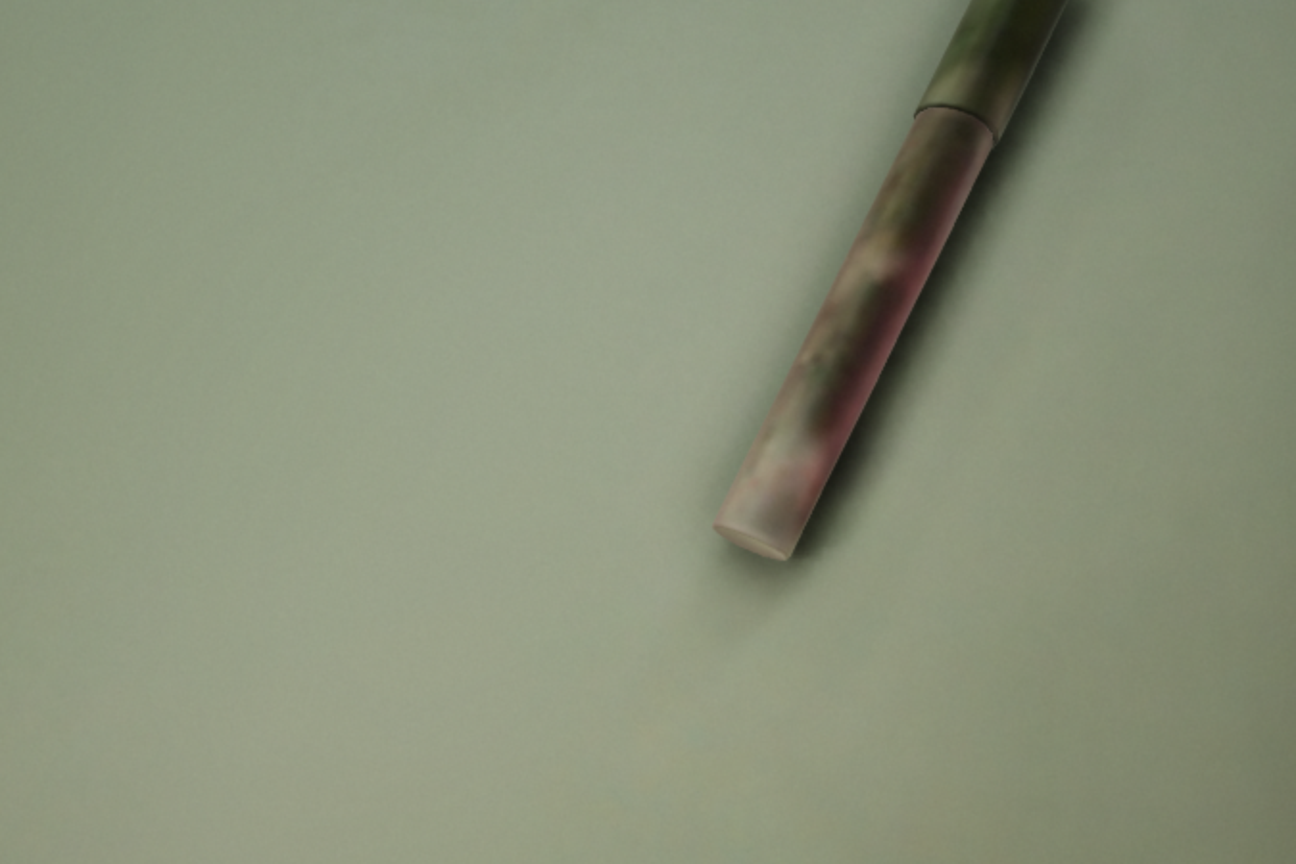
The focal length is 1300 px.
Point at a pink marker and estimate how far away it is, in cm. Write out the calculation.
Pixel: (916, 202)
Opposite edges: (746, 549), (964, 113)
Apparent size = sqrt((964 - 746)**2 + (549 - 113)**2) = 487 px
Real size ~ 6.9 cm
Distance = focal length * real size / apparent size = 1300 * 6.9 / 487 = 18.4 cm
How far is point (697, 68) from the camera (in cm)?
20.8
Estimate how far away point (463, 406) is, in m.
0.206
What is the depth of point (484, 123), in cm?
21.5
